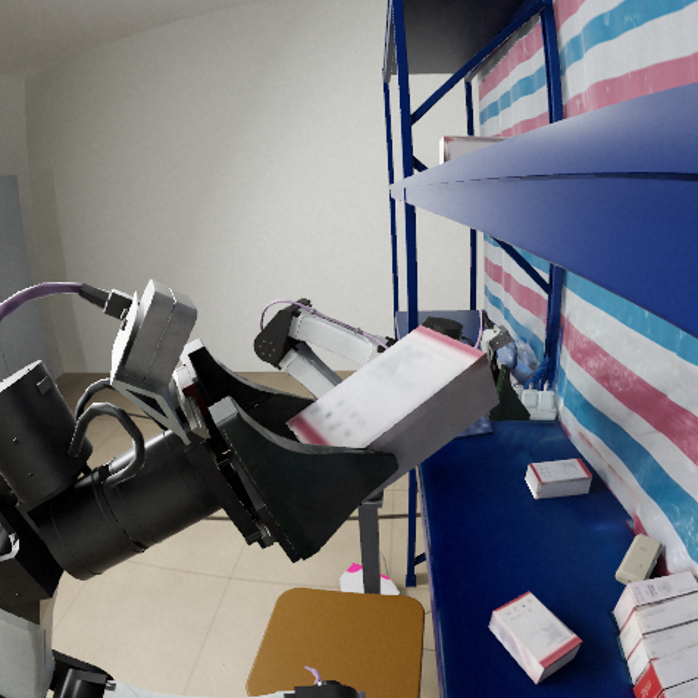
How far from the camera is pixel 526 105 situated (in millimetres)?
1227

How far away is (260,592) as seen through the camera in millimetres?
1466

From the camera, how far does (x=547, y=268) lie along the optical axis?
124.9cm

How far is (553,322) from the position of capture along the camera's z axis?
1124 millimetres

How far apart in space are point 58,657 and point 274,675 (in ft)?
1.88

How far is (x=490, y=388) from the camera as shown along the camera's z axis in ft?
0.96

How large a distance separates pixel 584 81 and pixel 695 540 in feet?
3.06

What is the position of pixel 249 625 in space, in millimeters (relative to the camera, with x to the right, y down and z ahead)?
(-343, 939, 1322)

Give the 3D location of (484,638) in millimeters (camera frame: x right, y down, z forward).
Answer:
(197, 422, 548)

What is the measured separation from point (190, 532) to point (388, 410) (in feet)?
6.01

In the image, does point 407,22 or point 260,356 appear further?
point 407,22

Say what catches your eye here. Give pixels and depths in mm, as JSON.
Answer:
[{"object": "white box", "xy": [537, 473], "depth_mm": 846}]

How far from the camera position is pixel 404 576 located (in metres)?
1.51

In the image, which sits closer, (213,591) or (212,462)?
(212,462)

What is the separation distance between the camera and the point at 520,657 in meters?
0.49

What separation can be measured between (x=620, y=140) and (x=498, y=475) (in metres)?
0.93

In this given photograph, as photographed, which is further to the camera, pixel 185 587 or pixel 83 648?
pixel 185 587

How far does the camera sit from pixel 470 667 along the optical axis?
1.650ft
